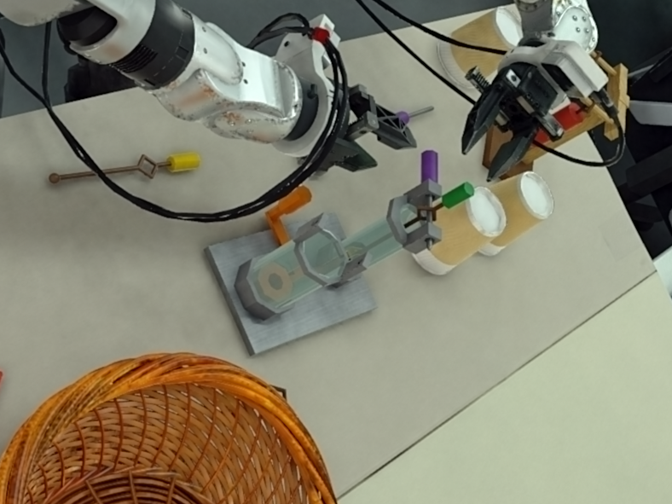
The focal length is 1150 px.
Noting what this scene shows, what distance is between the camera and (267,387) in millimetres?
870

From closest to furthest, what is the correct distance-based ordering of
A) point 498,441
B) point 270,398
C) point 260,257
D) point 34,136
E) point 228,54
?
1. point 228,54
2. point 270,398
3. point 34,136
4. point 260,257
5. point 498,441

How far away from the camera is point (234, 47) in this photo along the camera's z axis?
0.83 m

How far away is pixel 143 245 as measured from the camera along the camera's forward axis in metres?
0.95

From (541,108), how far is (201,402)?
0.39m

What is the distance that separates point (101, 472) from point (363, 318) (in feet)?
1.08

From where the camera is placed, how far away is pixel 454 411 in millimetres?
1123

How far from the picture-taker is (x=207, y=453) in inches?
34.60

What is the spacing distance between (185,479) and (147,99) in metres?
0.34

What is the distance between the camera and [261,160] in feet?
3.54

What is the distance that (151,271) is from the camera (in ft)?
3.11

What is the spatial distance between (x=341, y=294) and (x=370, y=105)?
0.729 feet

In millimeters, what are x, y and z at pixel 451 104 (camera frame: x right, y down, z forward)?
(132, -169, 1315)

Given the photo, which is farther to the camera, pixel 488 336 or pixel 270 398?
pixel 488 336

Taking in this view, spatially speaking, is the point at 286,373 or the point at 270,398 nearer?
the point at 270,398

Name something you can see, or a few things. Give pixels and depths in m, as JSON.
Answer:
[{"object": "yellow cylinder", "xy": [181, 161], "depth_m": 0.996}, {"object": "translucent cylindrical container", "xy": [292, 288], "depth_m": 0.955}]

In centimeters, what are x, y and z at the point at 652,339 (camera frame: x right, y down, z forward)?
(39.2, 10.9, 140.9)

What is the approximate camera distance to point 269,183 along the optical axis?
3.529 feet
